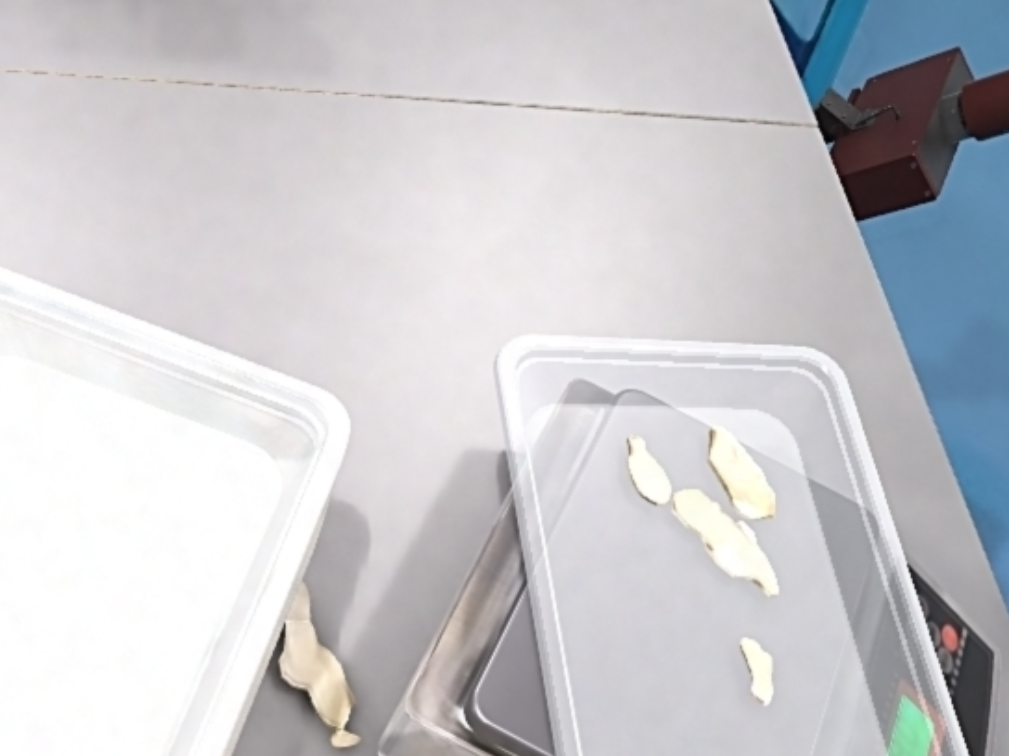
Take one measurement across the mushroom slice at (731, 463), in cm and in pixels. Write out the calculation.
True span ≈ 4.7 cm
Edge pixels: (711, 428), (764, 518)
Span in the image = √((764 − 711)² + (518 − 428)²) = 104 px
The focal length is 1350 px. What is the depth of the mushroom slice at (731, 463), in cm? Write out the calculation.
Distance from the camera = focal length × true span ÷ span in the image = 1350 × 4.7 ÷ 104 = 61.0 cm
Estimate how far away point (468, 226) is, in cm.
74.9
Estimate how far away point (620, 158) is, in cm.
81.0
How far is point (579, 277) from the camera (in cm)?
75.0
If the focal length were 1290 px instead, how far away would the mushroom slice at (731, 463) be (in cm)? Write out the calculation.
Distance from the camera = focal length × true span ÷ span in the image = 1290 × 4.7 ÷ 104 = 58.3 cm
